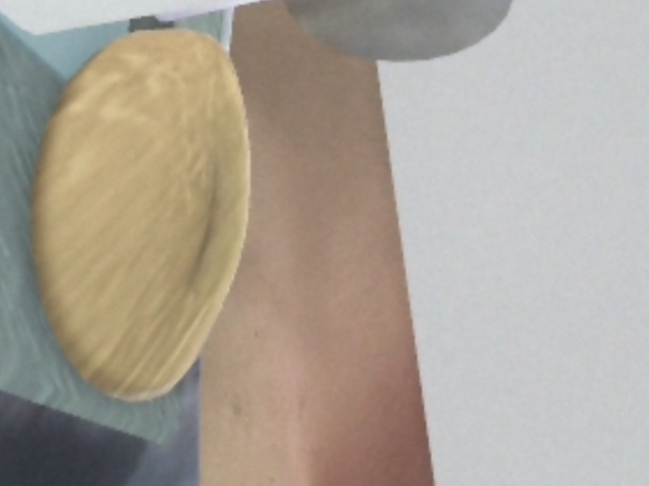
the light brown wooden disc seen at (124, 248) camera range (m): 0.47
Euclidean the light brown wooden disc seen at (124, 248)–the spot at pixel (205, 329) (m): 0.11
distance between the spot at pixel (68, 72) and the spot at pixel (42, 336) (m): 0.14
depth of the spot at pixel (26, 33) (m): 0.45
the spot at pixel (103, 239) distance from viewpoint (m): 0.46
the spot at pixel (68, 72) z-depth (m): 0.48
